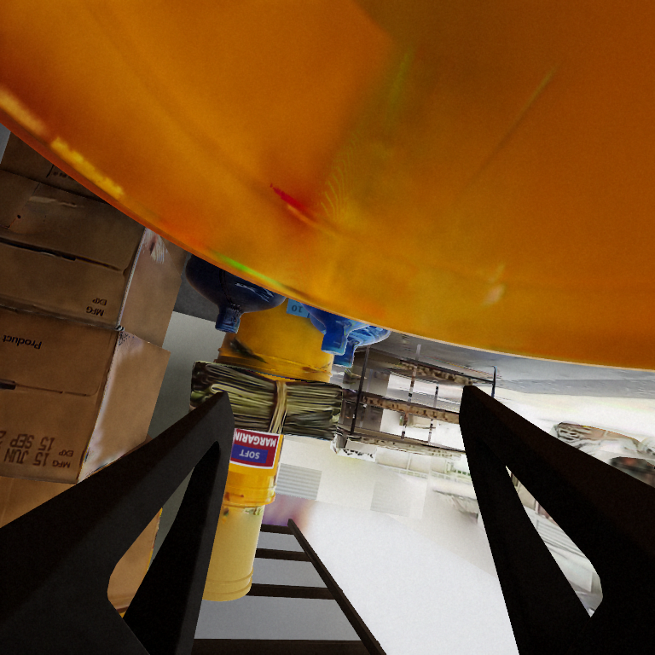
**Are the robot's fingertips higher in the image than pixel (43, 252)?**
No.

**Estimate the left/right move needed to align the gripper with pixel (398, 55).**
Right by 2.0 inches.

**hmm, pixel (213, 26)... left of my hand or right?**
Left.

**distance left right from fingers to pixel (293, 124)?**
Left by 1.4 inches.

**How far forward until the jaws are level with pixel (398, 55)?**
Around 13.1 inches.

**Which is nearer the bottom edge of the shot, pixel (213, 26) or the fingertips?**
The fingertips.

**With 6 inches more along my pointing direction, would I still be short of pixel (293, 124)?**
Yes.

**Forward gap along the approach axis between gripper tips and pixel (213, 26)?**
Around 7.0 inches.

